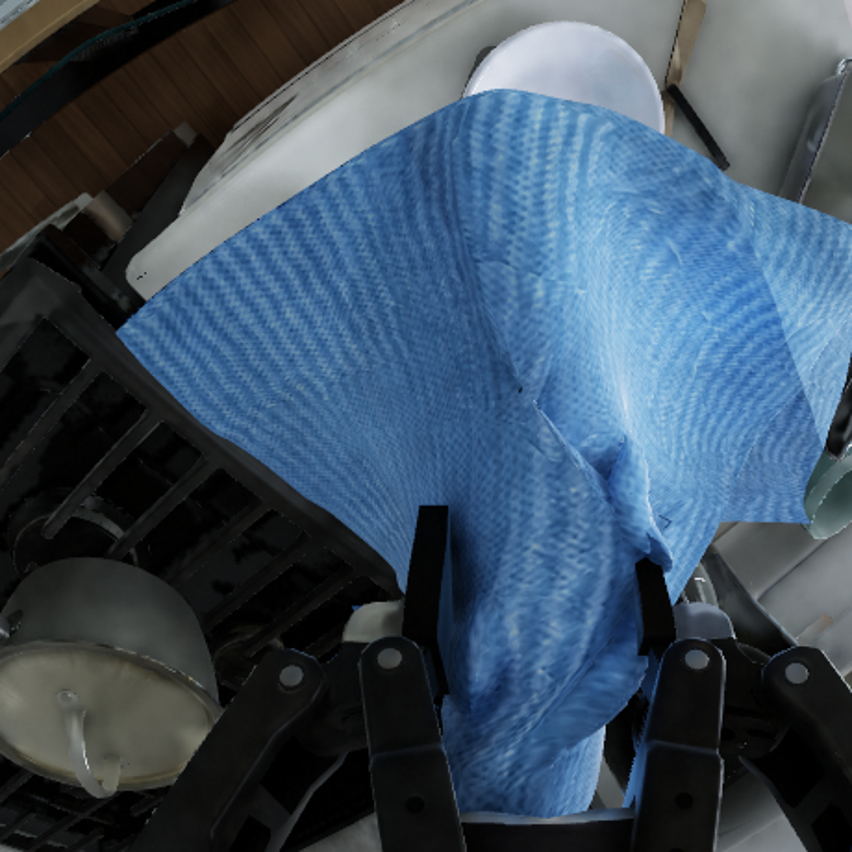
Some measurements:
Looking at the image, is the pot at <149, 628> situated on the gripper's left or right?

Left.

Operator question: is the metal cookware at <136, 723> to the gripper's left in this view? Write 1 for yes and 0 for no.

1

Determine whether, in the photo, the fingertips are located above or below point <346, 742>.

Above.

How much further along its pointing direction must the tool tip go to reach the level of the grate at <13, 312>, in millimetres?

149 mm.

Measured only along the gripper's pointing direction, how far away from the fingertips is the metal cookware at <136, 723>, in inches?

1.8 in.

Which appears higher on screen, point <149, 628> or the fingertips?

The fingertips.

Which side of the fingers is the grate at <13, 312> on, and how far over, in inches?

Left: 11.2 in.

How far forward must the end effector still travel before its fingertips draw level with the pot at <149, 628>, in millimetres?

92 mm.

